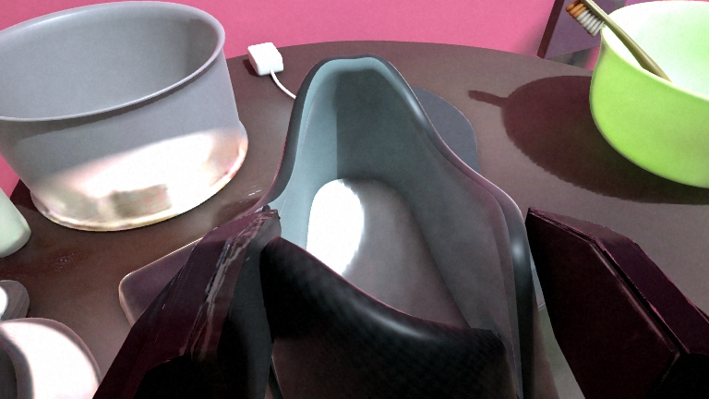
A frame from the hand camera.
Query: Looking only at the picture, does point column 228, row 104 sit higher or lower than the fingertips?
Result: In the picture, point column 228, row 104 appears higher than the fingertips.
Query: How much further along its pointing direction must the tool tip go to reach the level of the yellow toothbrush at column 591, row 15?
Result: Moving straight along its axis, the tool tip reaches the level of the yellow toothbrush at column 591, row 15 after 25.6 cm.
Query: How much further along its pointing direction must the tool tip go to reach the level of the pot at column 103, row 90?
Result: Moving straight along its axis, the tool tip reaches the level of the pot at column 103, row 90 after 27.5 cm.
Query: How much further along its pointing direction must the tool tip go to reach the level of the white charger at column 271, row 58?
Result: Moving straight along its axis, the tool tip reaches the level of the white charger at column 271, row 58 after 35.6 cm.
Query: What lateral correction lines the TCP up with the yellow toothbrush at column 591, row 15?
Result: To line the gripper up with the yellow toothbrush at column 591, row 15, it needs to move 17.1 cm right.
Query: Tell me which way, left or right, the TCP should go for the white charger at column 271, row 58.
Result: With the gripper as reference, the white charger at column 271, row 58 sits to the left.
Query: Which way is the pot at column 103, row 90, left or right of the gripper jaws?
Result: With respect to the fingers, the pot at column 103, row 90 is located on the left.
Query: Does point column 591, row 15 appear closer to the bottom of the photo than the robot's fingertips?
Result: No.
